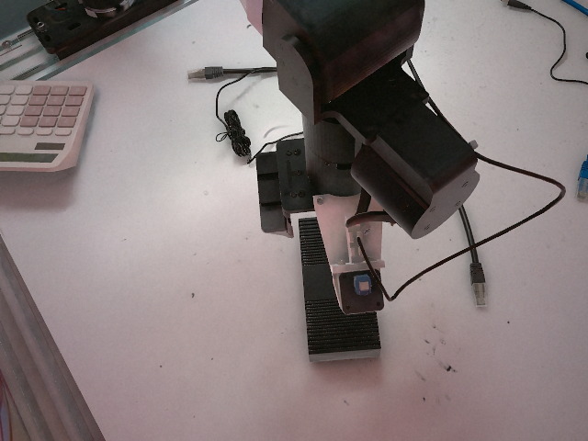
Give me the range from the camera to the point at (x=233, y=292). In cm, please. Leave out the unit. 67.6
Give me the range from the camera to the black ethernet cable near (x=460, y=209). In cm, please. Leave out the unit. 69.4
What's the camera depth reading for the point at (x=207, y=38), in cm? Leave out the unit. 83.1
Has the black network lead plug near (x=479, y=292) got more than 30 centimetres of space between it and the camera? Yes
